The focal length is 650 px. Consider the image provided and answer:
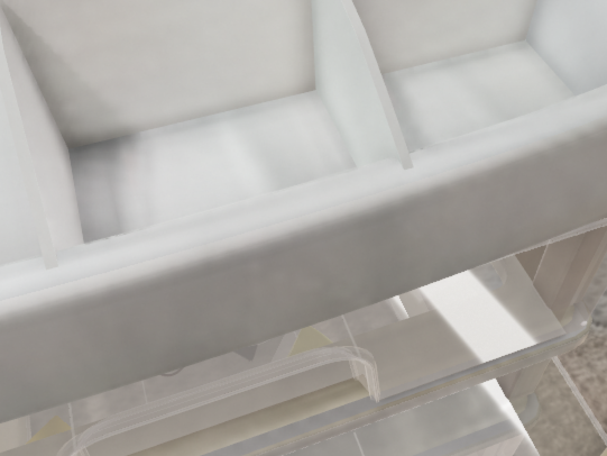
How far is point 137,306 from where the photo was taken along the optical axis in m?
0.104

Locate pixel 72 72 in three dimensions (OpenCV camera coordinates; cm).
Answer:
(-4.5, -3.0, 13.2)

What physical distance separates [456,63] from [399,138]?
0.058 meters

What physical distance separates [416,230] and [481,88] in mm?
54

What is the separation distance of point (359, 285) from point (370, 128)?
0.029 metres

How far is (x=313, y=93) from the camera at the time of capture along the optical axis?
0.501ft

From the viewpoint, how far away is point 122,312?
0.342 feet

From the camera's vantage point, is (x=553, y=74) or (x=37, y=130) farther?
(x=553, y=74)

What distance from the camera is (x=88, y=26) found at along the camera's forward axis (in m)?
0.126

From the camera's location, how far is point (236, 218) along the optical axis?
10.4 centimetres

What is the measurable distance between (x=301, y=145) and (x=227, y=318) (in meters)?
0.046

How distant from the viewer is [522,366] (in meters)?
0.178

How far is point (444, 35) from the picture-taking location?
15.3 centimetres

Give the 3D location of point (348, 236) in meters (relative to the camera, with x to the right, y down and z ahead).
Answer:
(0.008, 0.001, 0.109)

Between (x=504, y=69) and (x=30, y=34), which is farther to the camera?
(x=504, y=69)

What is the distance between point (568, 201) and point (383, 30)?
56mm

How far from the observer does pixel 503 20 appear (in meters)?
0.155

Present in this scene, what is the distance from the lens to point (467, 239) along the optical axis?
121mm

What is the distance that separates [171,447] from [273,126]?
8.4 cm

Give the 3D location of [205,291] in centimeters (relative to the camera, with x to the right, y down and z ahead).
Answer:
(-1.6, 1.0, 10.7)
